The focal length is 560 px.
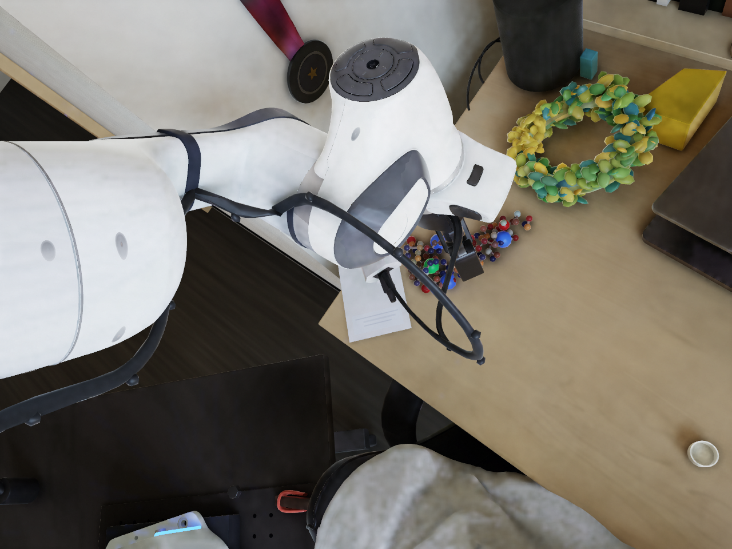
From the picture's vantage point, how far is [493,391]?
0.692 m

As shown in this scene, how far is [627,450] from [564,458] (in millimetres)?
68

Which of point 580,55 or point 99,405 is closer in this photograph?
point 580,55

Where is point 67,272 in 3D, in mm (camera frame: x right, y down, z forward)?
(-127, -1, 238)

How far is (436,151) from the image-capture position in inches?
18.46

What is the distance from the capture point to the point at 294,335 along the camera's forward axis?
5.547 feet

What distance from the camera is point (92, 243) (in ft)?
0.806

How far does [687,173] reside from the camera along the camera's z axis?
0.634 meters

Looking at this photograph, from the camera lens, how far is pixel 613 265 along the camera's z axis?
69.0cm

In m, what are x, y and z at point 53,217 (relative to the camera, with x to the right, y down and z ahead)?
(-0.132, -0.024, 0.236)

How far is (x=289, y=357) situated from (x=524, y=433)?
1.094 meters

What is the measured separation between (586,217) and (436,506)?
404 mm

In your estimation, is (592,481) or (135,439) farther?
(135,439)

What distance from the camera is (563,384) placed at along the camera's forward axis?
666 mm

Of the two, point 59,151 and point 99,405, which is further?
point 99,405

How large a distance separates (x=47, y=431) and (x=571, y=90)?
3.206ft

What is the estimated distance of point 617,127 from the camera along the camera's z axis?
26.19 inches
